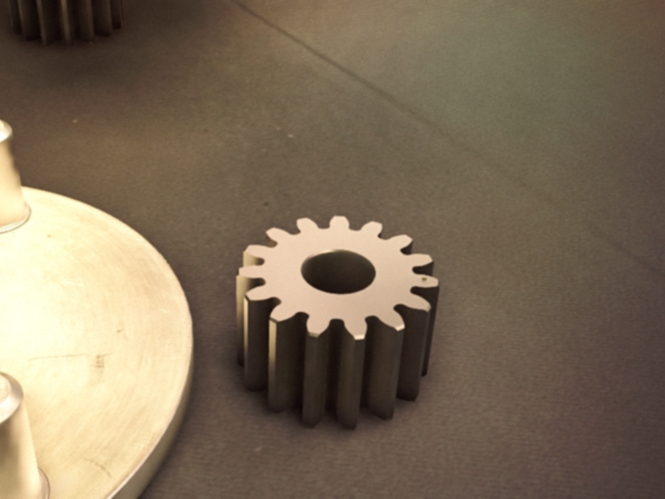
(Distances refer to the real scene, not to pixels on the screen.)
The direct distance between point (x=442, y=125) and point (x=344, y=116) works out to 0.032 meters.
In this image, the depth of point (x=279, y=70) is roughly 0.334 meters.
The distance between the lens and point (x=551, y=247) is 0.253 meters.
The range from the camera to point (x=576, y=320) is 0.228 meters.
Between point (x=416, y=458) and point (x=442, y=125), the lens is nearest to point (x=416, y=458).
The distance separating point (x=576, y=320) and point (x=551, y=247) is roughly 0.030 meters.
